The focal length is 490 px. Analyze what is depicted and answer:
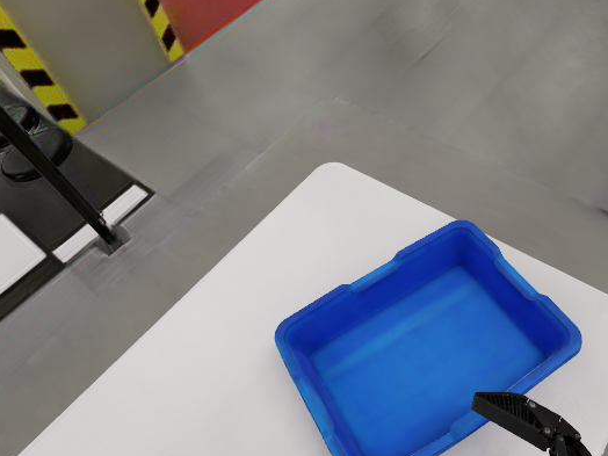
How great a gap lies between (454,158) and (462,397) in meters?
1.40

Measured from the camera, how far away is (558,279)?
2.236 feet

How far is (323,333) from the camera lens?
0.69 m

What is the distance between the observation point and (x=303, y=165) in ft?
6.67

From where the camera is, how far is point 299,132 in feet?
7.09

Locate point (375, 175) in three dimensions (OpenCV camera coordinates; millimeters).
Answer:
(280, -204, 1910)

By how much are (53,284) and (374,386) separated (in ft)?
5.36

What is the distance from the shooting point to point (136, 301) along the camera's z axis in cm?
179.8

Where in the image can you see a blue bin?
[363,341]

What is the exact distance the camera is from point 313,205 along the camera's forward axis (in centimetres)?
87.1

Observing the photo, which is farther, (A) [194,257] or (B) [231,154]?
(B) [231,154]

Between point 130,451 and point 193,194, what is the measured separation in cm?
147.0

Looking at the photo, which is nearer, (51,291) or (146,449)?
(146,449)

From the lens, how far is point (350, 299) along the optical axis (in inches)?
26.65

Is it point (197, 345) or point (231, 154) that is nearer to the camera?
point (197, 345)

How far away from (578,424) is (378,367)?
252 millimetres

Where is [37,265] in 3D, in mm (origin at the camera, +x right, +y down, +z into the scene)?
(-1020, 142, 2013)

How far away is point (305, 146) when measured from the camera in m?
2.10
